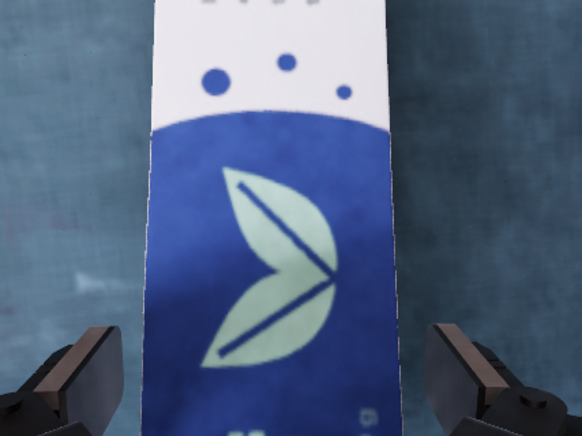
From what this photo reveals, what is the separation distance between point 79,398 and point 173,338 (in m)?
0.03

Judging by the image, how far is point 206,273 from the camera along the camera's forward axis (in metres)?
0.11

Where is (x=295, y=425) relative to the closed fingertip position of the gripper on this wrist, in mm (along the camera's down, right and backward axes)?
(5, 5, 44)

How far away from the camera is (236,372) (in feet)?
0.35

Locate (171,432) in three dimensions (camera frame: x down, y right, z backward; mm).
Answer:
(43, -24, -105)

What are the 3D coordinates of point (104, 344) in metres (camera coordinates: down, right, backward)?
(0.031, -0.046, -0.128)

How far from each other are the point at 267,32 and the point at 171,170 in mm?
39

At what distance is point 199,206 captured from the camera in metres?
0.11

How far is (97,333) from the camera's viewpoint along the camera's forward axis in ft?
0.44

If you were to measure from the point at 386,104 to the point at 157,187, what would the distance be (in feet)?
0.18

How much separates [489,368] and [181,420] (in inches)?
2.65

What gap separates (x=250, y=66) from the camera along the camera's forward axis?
0.389 ft

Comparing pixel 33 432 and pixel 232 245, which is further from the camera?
pixel 232 245

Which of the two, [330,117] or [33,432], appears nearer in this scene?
[33,432]

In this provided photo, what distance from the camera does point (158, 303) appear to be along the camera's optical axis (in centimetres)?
10.9

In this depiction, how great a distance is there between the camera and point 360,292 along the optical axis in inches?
4.38

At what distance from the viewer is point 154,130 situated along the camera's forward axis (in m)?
0.12

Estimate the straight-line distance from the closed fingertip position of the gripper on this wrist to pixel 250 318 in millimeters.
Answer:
44

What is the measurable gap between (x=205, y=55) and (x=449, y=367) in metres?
0.09

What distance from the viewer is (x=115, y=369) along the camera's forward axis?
0.14 meters

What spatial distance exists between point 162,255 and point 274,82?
0.05 m

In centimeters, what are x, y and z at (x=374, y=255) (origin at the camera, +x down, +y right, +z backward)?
(0.8, 1.8, -11.3)

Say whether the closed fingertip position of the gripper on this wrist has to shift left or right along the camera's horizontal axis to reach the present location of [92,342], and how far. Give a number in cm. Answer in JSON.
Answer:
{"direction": "left", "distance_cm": 4.4}

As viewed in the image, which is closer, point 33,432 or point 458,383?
point 33,432
